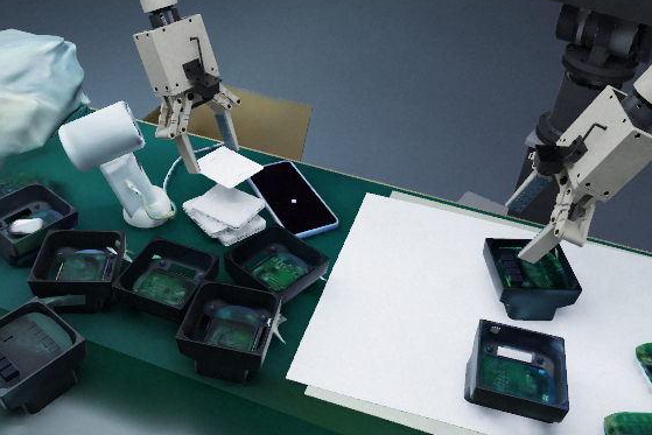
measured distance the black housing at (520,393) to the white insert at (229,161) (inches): 18.0
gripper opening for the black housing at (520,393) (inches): 3.8
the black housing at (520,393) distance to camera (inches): 25.0
